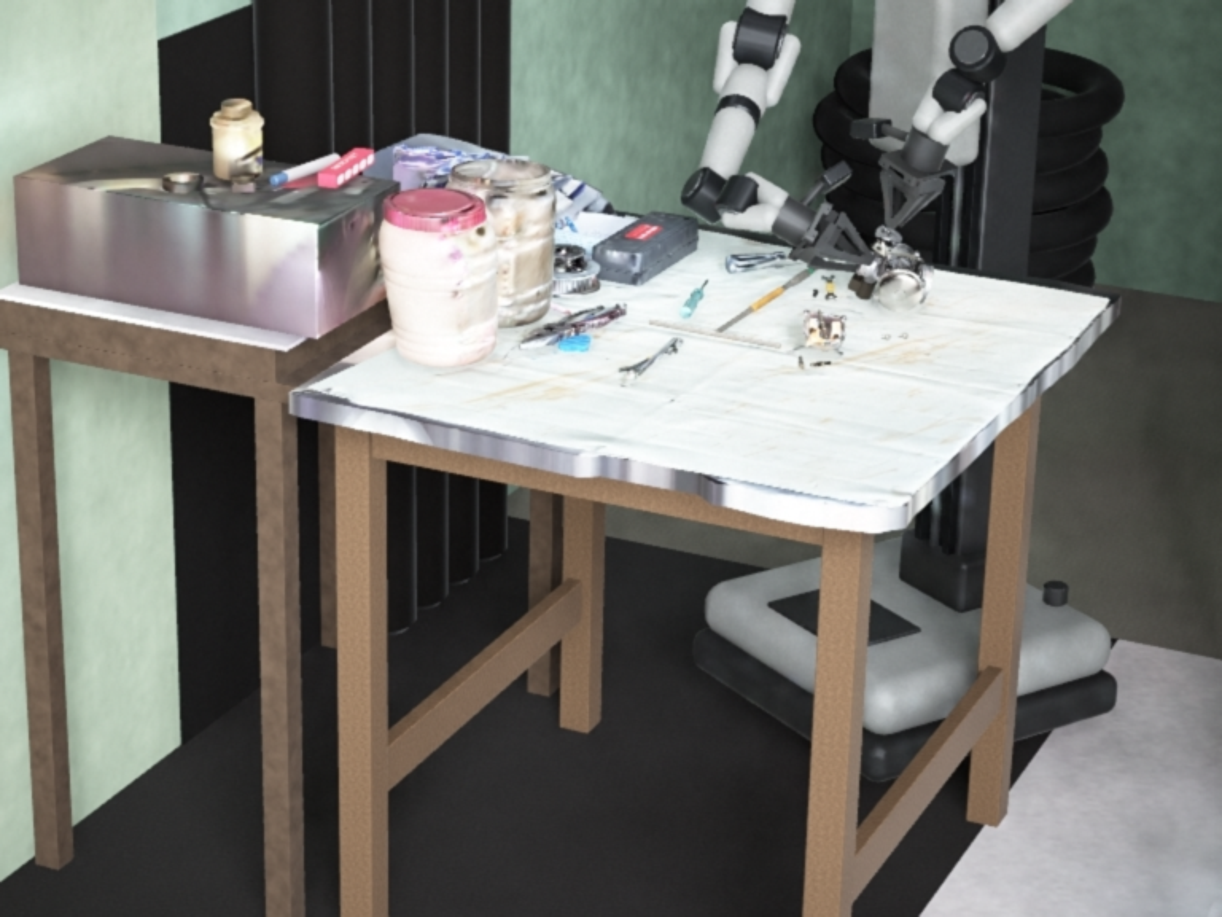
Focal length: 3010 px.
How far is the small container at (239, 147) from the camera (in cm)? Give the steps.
True span ≈ 9.9 cm
Edge pixels: (237, 98), (237, 174)
Span in pixels = 174 − 98 = 76 px
Depth = focal length × true span ÷ span in pixels = 3010 × 9.9 ÷ 76 = 392.1 cm
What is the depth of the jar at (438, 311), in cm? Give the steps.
True span ≈ 18.1 cm
Edge pixels: (438, 232), (438, 367)
Span in pixels = 367 − 232 = 135 px
Depth = focal length × true span ÷ span in pixels = 3010 × 18.1 ÷ 135 = 403.6 cm
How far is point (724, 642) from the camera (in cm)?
476.1
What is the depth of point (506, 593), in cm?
520.5
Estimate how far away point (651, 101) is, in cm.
591.5
